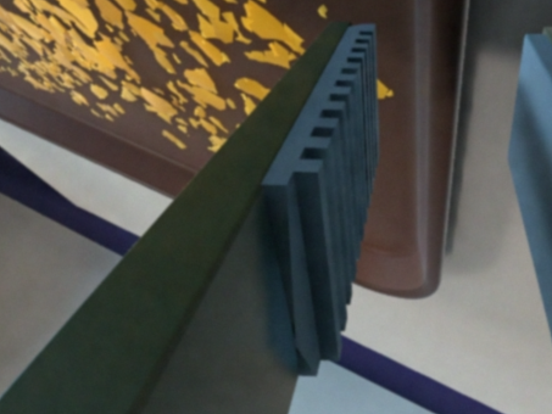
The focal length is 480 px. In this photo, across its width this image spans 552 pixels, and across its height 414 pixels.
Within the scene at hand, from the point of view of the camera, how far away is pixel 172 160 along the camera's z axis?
0.28 m

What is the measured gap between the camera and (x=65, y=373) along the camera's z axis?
0.03 metres

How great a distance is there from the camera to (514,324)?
0.725 feet

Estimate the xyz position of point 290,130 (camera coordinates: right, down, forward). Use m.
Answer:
(0.002, -0.007, 0.045)

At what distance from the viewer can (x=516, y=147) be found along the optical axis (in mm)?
70

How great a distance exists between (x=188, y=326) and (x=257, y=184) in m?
0.01

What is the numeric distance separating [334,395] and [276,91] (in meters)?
0.50

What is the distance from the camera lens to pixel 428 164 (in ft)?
0.37

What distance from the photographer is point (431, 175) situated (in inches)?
4.52

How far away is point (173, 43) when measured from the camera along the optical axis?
0.17 m

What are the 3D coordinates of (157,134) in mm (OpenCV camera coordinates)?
(-53, -37, 263)

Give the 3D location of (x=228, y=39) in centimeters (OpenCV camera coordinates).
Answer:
(-1.1, -4.9, 14.6)

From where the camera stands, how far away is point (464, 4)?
7.0 centimetres

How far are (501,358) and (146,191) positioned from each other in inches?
11.50

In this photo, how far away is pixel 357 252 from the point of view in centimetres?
6.4
